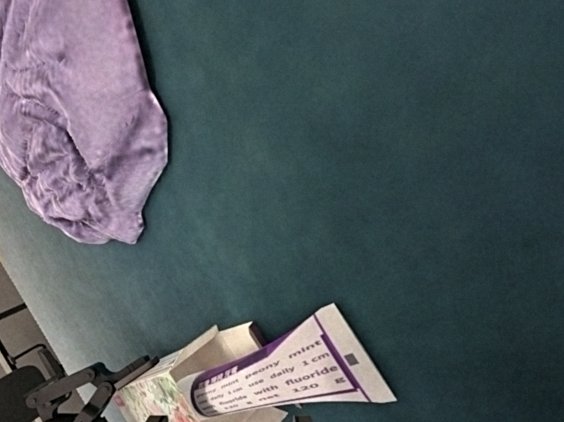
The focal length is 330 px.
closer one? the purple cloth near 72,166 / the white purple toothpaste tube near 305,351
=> In the depth comparison of the purple cloth near 72,166 and the white purple toothpaste tube near 305,351, the closer one is the white purple toothpaste tube.
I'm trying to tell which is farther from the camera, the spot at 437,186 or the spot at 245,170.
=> When the spot at 437,186 and the spot at 245,170 are compared by camera distance, the farther is the spot at 245,170.
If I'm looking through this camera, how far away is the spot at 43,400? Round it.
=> The camera sees the spot at 43,400 at a depth of 10 inches.
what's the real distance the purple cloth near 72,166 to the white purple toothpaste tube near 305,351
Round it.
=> The actual distance between the purple cloth near 72,166 and the white purple toothpaste tube near 305,351 is close to 7 inches.
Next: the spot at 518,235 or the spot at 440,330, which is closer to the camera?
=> Between the spot at 518,235 and the spot at 440,330, the one more in the foreground is the spot at 518,235.
